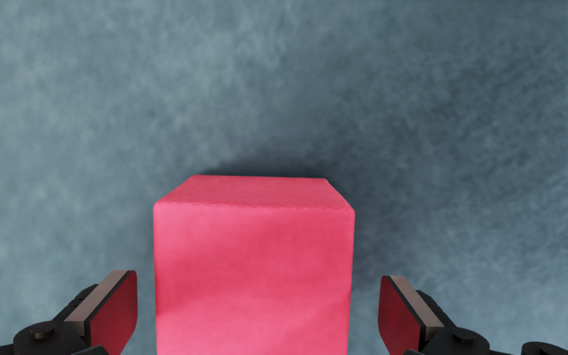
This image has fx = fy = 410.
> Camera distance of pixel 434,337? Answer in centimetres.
~10.1 centimetres
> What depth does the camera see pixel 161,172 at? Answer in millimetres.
~208 millimetres
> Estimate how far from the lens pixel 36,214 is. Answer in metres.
~0.209 metres
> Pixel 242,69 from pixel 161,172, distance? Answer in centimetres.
~6.6 centimetres
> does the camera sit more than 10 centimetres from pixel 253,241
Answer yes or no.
yes
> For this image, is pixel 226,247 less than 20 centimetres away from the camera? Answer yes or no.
yes
